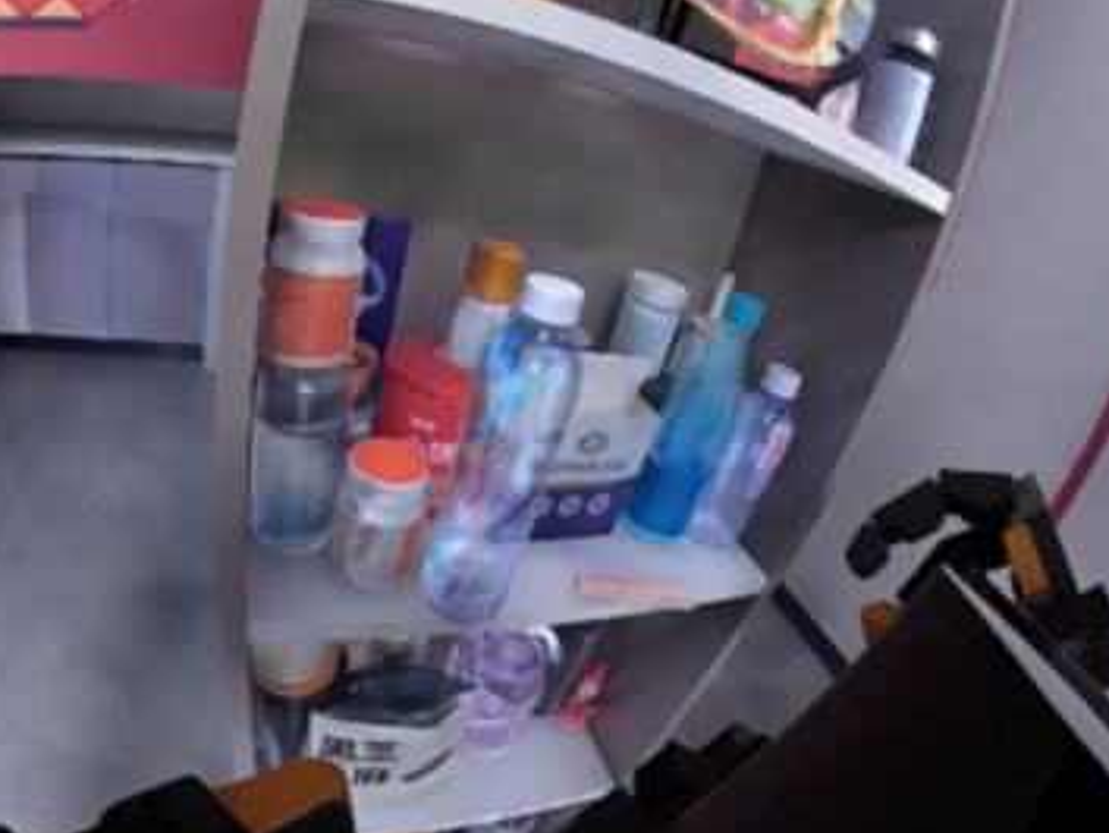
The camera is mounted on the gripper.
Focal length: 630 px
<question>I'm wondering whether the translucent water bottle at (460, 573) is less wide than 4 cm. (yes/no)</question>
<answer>no</answer>
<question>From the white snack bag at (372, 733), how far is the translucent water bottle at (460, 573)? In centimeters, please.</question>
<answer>roughly 29.3 cm</answer>
